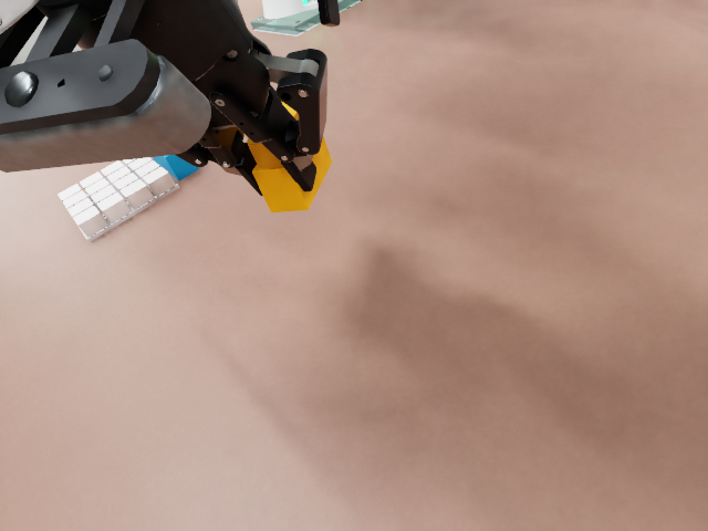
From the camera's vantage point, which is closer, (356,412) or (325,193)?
(356,412)

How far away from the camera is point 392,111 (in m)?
0.645

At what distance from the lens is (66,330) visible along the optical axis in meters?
0.491

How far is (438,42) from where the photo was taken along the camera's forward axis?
774 millimetres

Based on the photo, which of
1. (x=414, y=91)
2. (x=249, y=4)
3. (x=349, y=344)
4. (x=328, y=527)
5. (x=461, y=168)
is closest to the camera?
(x=328, y=527)

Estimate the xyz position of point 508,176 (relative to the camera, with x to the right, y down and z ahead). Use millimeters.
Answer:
(147, -85, 476)

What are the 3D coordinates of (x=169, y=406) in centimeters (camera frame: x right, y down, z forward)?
(-14.0, 10.8, 38.2)

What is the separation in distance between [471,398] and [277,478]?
0.132 metres

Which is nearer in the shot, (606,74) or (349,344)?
(349,344)

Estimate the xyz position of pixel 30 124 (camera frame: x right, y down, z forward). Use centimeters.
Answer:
(-11.9, -5.2, 18.4)

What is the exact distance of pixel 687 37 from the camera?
0.576 m

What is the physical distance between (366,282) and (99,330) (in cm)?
26.3

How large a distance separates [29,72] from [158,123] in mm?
57

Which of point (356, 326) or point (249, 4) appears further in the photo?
point (249, 4)

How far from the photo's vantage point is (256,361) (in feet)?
1.285

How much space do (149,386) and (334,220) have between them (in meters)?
0.226

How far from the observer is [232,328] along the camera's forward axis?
427mm

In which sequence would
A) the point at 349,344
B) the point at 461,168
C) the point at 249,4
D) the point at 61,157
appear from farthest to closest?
the point at 249,4, the point at 461,168, the point at 349,344, the point at 61,157

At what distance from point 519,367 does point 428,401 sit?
2.46 inches

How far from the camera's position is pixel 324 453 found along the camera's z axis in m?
0.318

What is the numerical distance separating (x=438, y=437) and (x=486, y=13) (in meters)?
0.735

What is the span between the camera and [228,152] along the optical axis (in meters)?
0.324

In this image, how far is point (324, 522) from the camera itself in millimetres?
286
